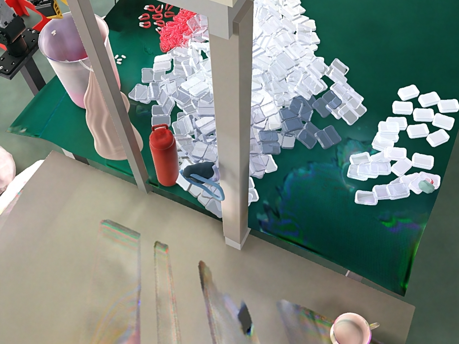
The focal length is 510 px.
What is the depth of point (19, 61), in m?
1.67
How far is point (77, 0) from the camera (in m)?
0.88
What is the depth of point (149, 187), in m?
1.50
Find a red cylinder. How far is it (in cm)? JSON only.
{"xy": [164, 154], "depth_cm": 129.7}
